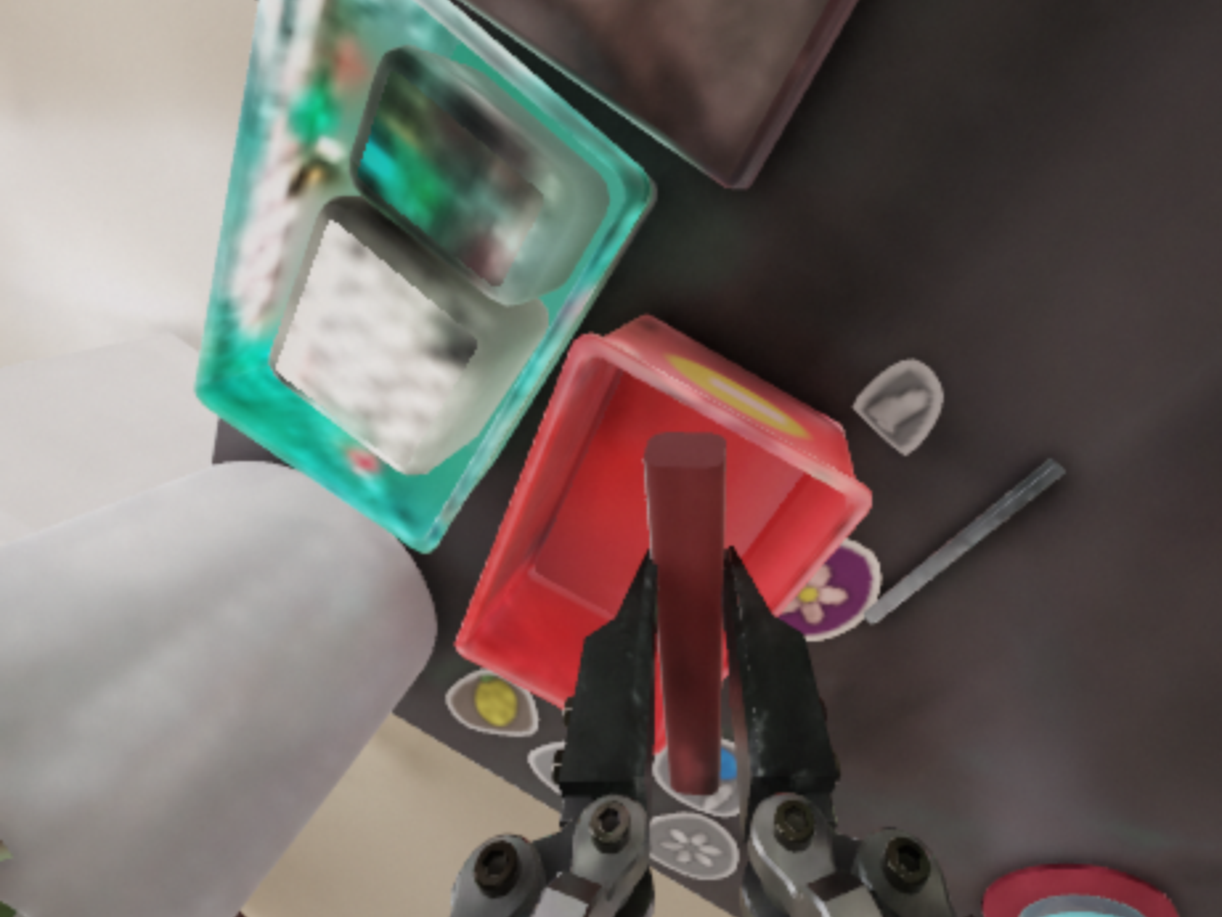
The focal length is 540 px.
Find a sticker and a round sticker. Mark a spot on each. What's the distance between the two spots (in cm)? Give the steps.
Sticker: at (703, 838), depth ≈ 33.4 cm
Round sticker: at (473, 698), depth ≈ 31.5 cm
Gap in the image plane ≈ 16.3 cm
Depth gap = 33.4 - 31.5 = 1.9 cm
Total distance = √(gap in the image plane² + depth gap²) = √(16.3² + 1.9²) = 16.4 cm
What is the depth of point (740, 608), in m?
0.105
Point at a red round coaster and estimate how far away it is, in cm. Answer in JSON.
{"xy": [1074, 881], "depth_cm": 27.8}
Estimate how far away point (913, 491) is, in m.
0.201
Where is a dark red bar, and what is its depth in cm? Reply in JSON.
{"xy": [690, 605], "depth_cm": 12.6}
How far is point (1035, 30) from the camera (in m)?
0.137
